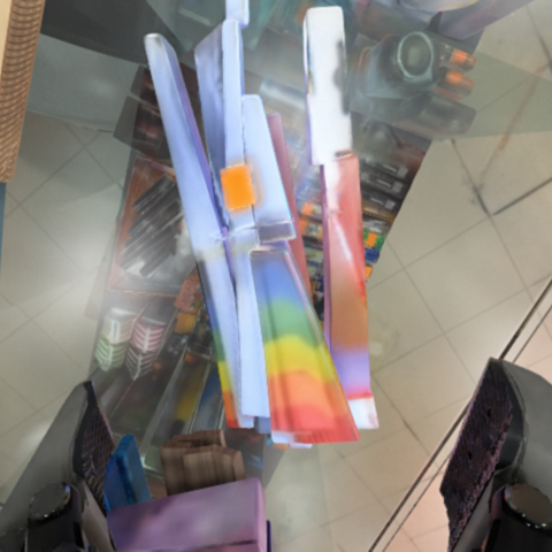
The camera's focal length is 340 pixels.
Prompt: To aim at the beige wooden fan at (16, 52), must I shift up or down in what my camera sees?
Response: up

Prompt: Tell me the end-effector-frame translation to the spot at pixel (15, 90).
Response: left by 141 millimeters / up by 85 millimeters / forward by 102 millimeters

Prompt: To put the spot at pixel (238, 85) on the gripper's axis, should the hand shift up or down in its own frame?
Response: up

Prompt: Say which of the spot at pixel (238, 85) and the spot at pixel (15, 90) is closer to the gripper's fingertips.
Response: the spot at pixel (238, 85)

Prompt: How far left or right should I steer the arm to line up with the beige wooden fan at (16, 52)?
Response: left by 134 millimeters

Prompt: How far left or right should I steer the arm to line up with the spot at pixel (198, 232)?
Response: left by 42 millimeters

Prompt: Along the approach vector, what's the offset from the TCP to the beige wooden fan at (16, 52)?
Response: ~102 millimeters

